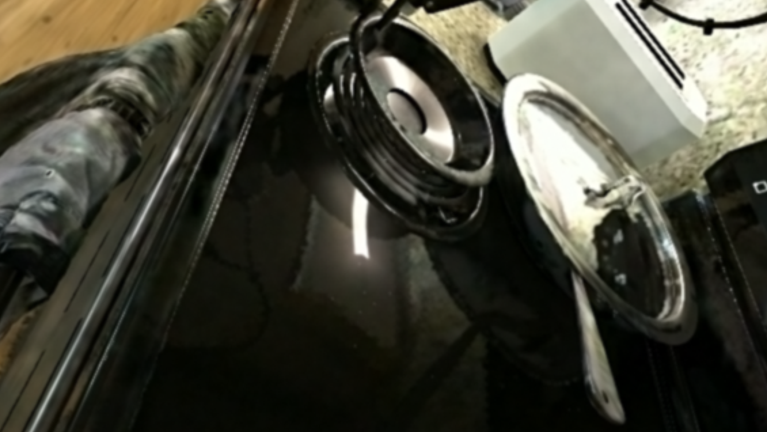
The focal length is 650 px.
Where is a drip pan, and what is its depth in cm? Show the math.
Pixel: (402, 79)
Edge pixels: (357, 16), (489, 181)
Size in pixels = sqrt((489 - 357)^2 + (181 - 16)^2) = 211 px
Real size: about 18.3 cm
Distance from the camera = focal length * real size / size in pixels = 650 * 18.3 / 211 = 56.4 cm
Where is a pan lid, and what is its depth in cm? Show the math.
Pixel: (635, 228)
Edge pixels: (513, 78), (687, 340)
Size in pixels = sqrt((687 - 513)^2 + (340 - 78)^2) = 315 px
Real size: about 30.7 cm
Distance from the camera = focal length * real size / size in pixels = 650 * 30.7 / 315 = 63.3 cm
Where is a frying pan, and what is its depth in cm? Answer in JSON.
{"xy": [524, 211], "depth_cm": 59.0}
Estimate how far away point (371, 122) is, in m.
0.56
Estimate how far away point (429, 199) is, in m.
0.55
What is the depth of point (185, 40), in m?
0.56
